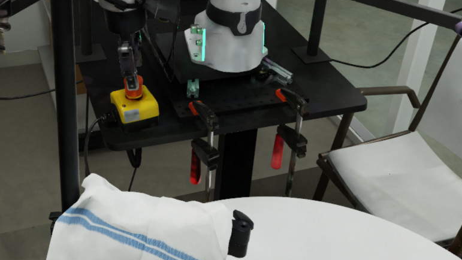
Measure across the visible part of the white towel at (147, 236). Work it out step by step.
Actual span ≈ 24.3 cm
Opposite edges: (61, 215), (226, 256)
Apparent span = sqrt((226 - 61)^2 + (256 - 215)^2) = 170 px
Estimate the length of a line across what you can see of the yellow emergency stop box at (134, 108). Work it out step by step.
Actual span ≈ 11.7 cm
Opposite edges: (100, 116), (158, 103)
Apparent span = sqrt((158 - 100)^2 + (116 - 103)^2) = 59 px
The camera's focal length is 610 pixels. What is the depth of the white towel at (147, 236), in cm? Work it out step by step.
Distance from the camera = focal length * actual span / apparent span = 610 * 24.3 / 170 = 87.2 cm
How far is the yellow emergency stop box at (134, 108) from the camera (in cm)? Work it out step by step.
Distance from the camera = focal length * actual span / apparent span = 610 * 11.7 / 59 = 121.0 cm
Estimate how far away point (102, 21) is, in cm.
163.3
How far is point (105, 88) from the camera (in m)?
1.348
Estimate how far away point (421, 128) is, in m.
2.031
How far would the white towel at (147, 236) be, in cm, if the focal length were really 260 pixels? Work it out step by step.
Distance from the camera = focal length * actual span / apparent span = 260 * 24.3 / 170 = 37.2 cm
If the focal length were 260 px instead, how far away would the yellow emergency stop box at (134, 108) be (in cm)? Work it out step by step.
Distance from the camera = focal length * actual span / apparent span = 260 * 11.7 / 59 = 51.6 cm
